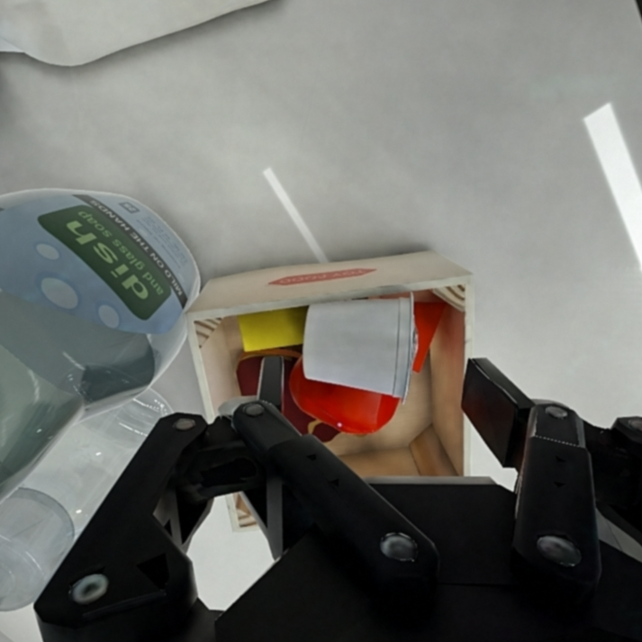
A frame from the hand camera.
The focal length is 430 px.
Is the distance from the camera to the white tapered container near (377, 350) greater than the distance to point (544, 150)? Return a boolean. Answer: False
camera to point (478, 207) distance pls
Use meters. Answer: ~0.247 meters.
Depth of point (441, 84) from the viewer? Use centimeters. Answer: ~22.6 centimeters.
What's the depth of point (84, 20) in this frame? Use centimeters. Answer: ~20.1 centimeters.
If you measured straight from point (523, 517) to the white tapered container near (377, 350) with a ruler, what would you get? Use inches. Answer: ~4.0 inches.
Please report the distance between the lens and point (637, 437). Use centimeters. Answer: ~11.2 centimeters.
